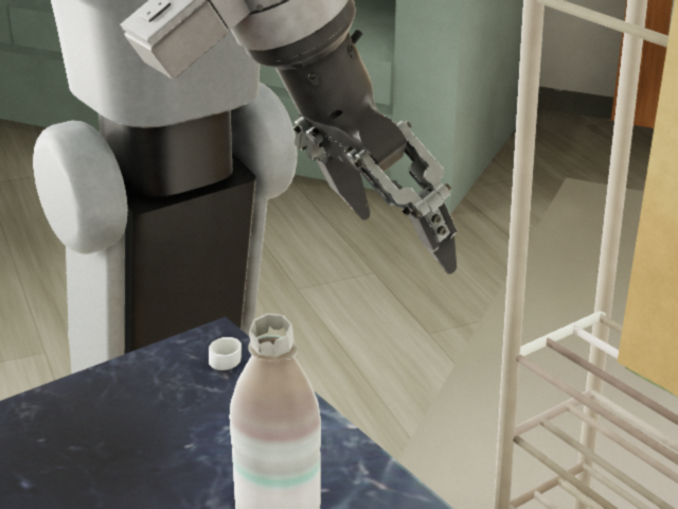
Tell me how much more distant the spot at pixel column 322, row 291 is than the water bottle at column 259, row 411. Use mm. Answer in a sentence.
Measured from the camera, the spot at pixel column 322, row 291 sits behind the water bottle at column 259, row 411 by 1872 millimeters.

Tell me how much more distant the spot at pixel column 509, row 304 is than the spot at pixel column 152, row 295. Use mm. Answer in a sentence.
Measured from the camera, the spot at pixel column 509, row 304 sits behind the spot at pixel column 152, row 295 by 262 millimeters.

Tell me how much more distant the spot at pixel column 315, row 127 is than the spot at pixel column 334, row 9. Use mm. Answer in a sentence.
Measured from the camera, the spot at pixel column 315, row 127 sits behind the spot at pixel column 334, row 9 by 95 millimeters.

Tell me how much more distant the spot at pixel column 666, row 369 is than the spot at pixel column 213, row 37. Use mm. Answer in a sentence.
Measured from the camera, the spot at pixel column 666, row 369 sits behind the spot at pixel column 213, row 37 by 684 millimeters.

